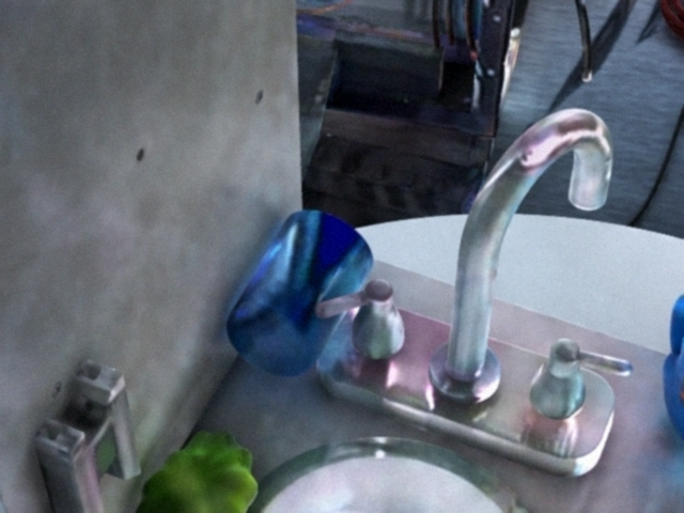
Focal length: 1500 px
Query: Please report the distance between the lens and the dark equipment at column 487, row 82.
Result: around 2376 mm
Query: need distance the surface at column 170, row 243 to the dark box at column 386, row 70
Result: around 1786 mm
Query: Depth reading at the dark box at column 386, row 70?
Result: around 2432 mm
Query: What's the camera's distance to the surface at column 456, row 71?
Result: around 2500 mm
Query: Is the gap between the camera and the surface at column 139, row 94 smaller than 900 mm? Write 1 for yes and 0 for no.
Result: 1
